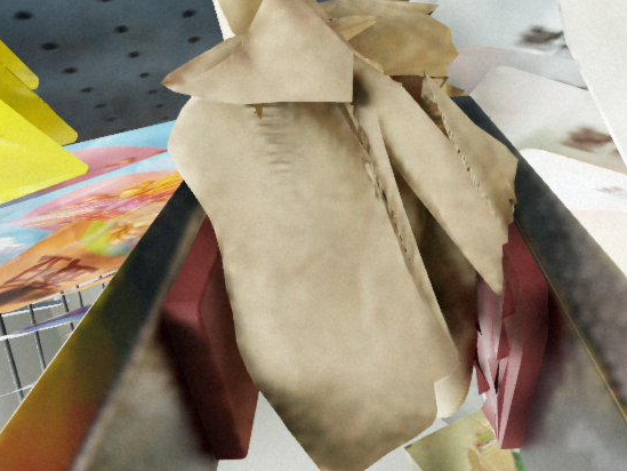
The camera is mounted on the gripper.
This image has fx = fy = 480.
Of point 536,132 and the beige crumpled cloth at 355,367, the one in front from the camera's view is the beige crumpled cloth at 355,367.
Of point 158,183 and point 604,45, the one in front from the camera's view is point 604,45.
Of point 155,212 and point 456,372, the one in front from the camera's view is point 456,372.
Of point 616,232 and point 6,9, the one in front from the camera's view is point 6,9.
